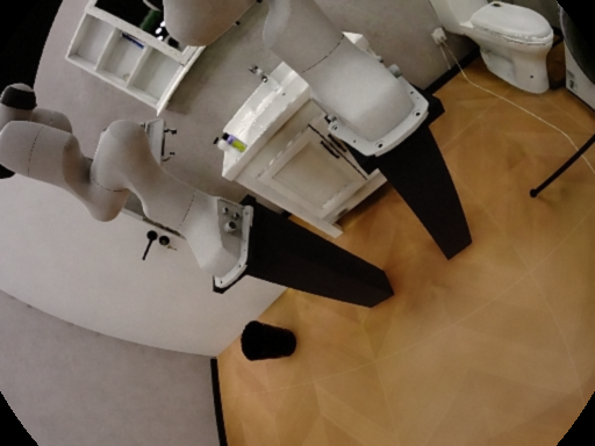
* **3D dist the black waste bin located at (260,345) to the vanity cabinet located at (300,178):** 104.9cm
* **direct distance the surface at (190,386)–the surface at (109,74):** 226.7cm
* **estimated depth of the surface at (190,386):** 150.0cm
* **the vanity cabinet located at (300,178) depth (from camera):** 105.8cm
* **the surface at (109,74) camera range:** 77.7cm
* **viewer distance to the black waste bin located at (260,345):** 134.1cm
* **the surface at (201,301) depth (from camera):** 134.8cm
* **the surface at (402,282) distance to camera:** 102.1cm
